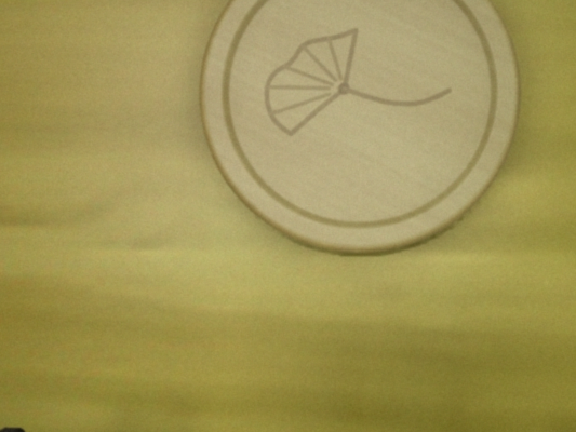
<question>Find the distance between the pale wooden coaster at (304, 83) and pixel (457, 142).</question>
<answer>4 cm</answer>
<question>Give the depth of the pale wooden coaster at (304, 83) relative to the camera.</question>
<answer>17 cm</answer>
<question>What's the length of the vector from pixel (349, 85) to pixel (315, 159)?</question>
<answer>2 cm</answer>
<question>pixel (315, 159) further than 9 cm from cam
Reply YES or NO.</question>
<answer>YES</answer>
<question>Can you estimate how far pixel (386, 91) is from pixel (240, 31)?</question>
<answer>4 cm</answer>
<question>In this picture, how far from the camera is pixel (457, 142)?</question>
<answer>17 cm</answer>
